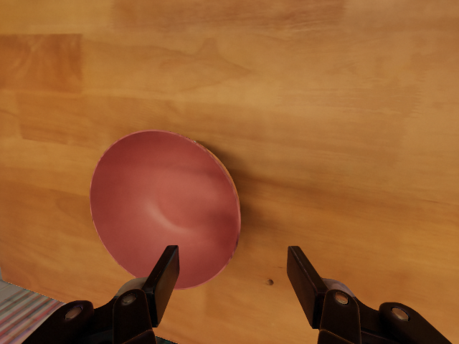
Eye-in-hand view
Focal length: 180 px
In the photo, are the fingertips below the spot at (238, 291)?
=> No
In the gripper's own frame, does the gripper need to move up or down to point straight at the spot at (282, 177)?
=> Up
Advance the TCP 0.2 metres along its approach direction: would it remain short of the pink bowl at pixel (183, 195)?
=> No
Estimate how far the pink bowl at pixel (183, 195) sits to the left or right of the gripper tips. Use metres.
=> Left 0.065 metres
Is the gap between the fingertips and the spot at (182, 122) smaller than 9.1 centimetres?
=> No
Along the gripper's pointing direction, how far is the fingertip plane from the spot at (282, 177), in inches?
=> ~3.5 inches
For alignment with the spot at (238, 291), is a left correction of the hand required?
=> No
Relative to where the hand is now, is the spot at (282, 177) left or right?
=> Right
